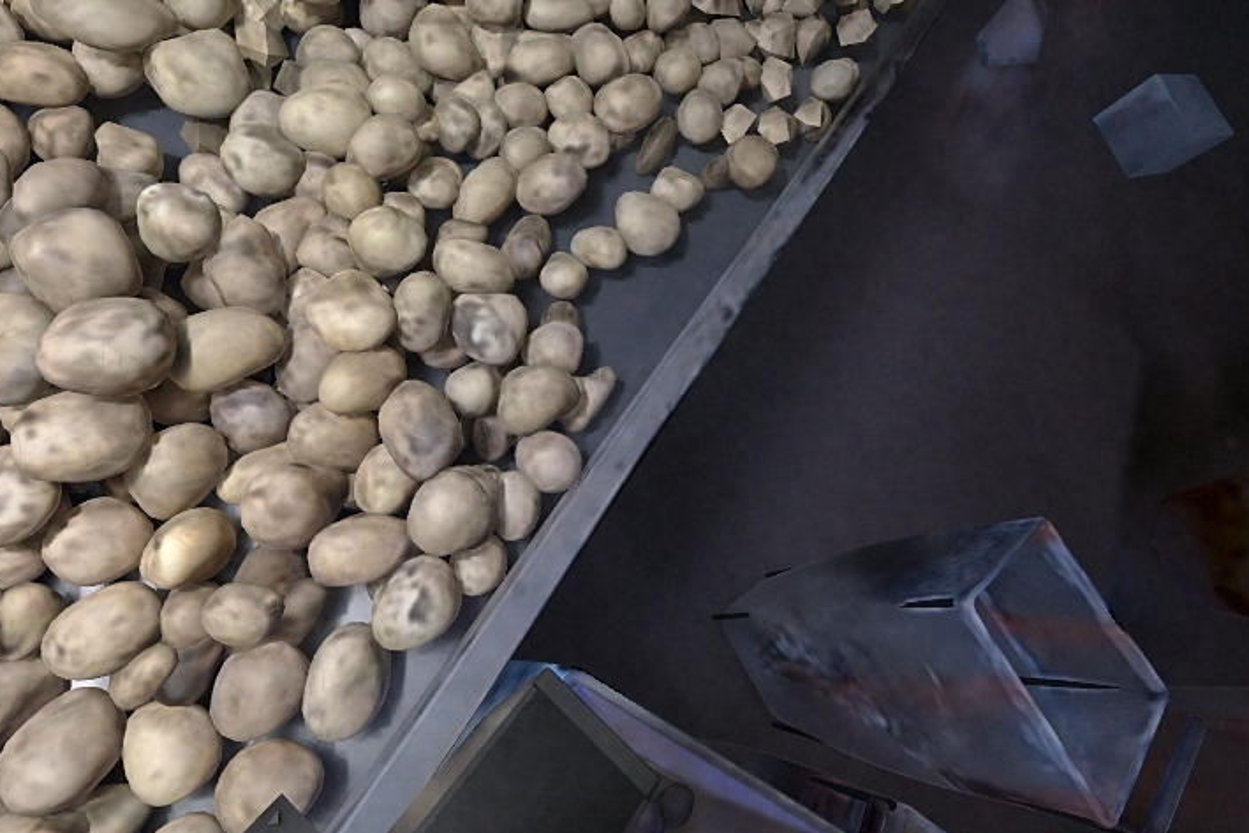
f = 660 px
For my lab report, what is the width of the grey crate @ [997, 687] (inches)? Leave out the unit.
14.5
